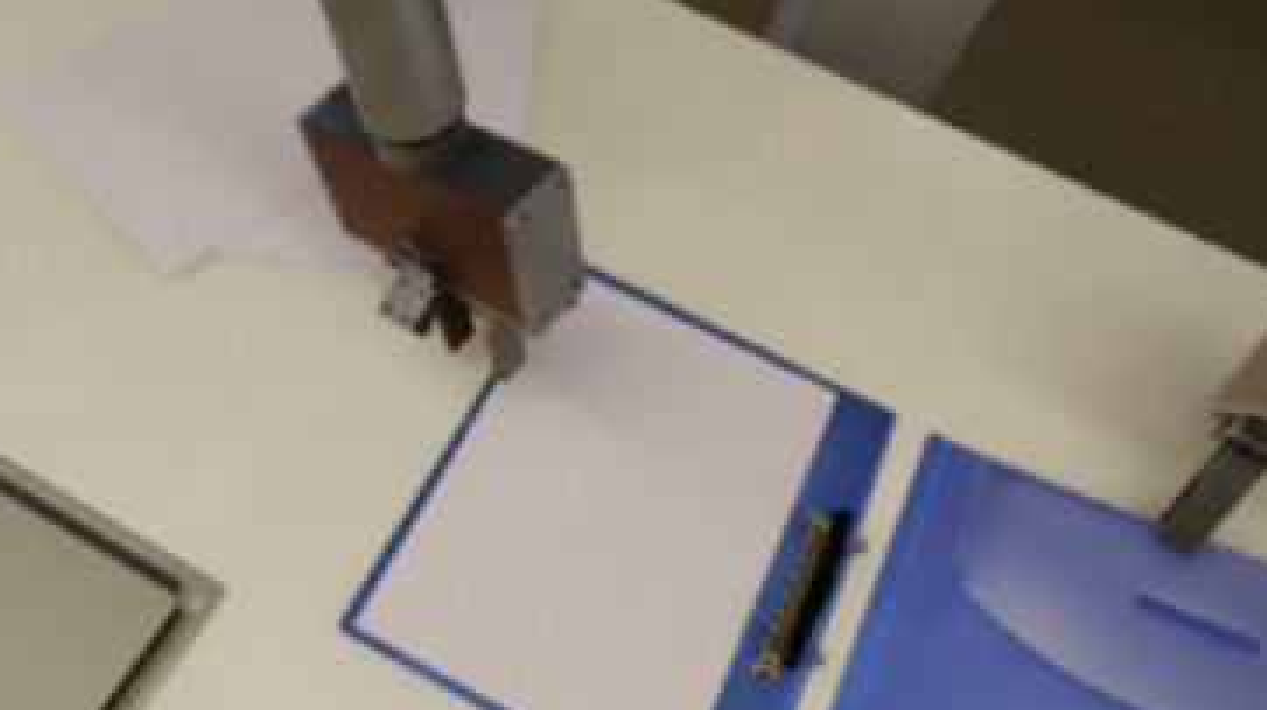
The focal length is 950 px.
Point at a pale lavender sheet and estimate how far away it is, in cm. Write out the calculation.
Location: (649, 498)
Edges: (463, 440), (755, 596)
Size in the image = sqrt((755 - 463)^2 + (596 - 440)^2) = 331 px
Physical size ≈ 20.8 cm
Distance from the camera = focal length * physical size / size in the image = 950 * 20.8 / 331 = 59.7 cm
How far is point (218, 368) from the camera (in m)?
0.63
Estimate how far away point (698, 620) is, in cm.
57.8
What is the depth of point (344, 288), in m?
0.66
